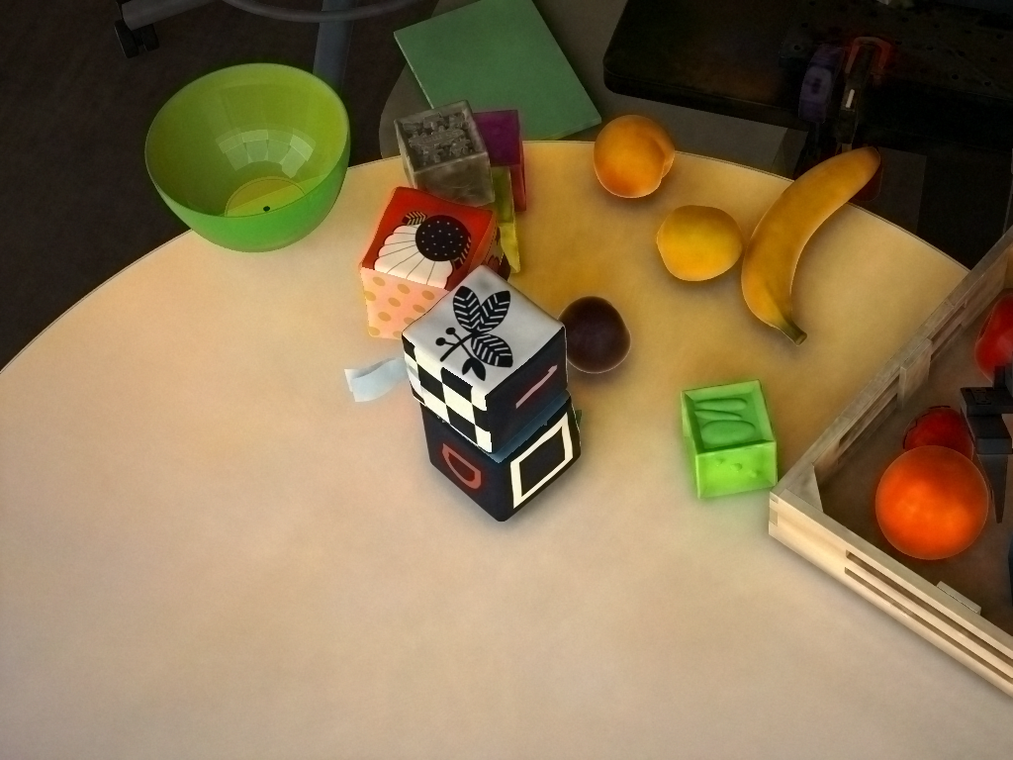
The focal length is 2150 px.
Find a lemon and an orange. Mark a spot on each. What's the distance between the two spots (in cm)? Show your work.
Lemon: pixel (718, 245), depth: about 153.5 cm
Orange: pixel (953, 506), depth: about 136.9 cm
Offset in the image plane: about 22.1 cm
Depth offset = 153.5 - 136.9 = 16.6 cm
Total distance = sqrt(offset in the image plane^2 + depth offset^2) = sqrt(22.1^2 + 16.6^2) = 27.6 cm
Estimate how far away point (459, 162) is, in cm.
152.4
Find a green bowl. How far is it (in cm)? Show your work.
Pixel: (251, 121)
Opposite edges: (144, 157), (349, 157)
Size in the image = 349 - 144 = 205 px
Actual size: about 15.6 cm
Depth = focal length * actual size / size in the image = 2150 * 15.6 / 205 = 163.6 cm
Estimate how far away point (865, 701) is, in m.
1.373
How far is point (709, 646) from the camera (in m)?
1.405
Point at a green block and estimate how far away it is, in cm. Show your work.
Pixel: (739, 423)
Opposite edges: (720, 384), (739, 491)
Size in the image = sqrt((739 - 720)^2 + (491 - 384)^2) = 109 px
Actual size: about 7.5 cm
Depth = focal length * actual size / size in the image = 2150 * 7.5 / 109 = 147.9 cm
